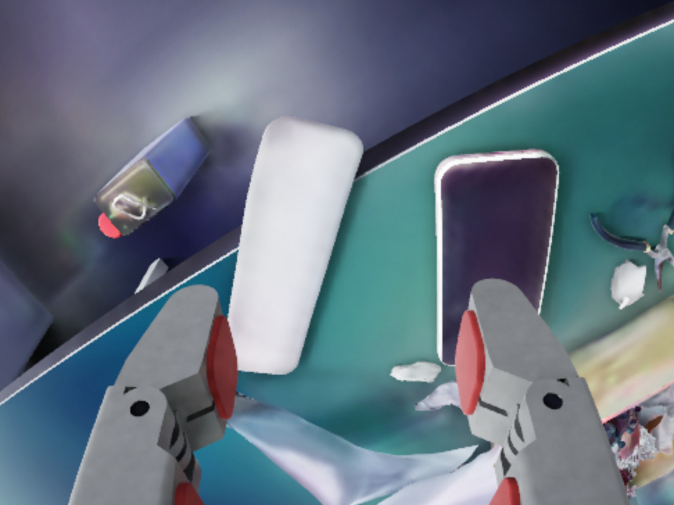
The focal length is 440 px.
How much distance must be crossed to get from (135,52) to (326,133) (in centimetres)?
91.5

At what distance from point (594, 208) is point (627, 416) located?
0.177m

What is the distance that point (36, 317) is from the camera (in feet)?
4.103

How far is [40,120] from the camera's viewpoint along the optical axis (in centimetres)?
95.8

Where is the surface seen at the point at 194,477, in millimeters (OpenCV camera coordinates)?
(-45, 70, 119)

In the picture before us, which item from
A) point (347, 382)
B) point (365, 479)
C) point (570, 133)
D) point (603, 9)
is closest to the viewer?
point (570, 133)

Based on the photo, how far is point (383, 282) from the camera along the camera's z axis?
29.2cm

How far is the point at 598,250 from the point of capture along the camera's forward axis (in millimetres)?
280

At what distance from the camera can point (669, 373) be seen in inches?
10.25

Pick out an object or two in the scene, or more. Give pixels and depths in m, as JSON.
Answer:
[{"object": "white rounded bar", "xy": [323, 163], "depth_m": 0.234}, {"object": "small blue container", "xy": [119, 217], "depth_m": 0.803}, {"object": "white tissue wad", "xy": [630, 275], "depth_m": 0.285}]

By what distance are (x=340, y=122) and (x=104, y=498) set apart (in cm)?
99.7

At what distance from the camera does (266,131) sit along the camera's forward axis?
22.6 centimetres

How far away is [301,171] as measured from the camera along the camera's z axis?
9.32 inches

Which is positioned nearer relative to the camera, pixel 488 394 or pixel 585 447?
pixel 585 447

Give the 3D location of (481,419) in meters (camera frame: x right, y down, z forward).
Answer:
(0.047, 0.054, 0.129)

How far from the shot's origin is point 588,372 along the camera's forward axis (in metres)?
0.309

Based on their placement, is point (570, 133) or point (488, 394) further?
point (570, 133)

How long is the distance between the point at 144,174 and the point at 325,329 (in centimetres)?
60.0
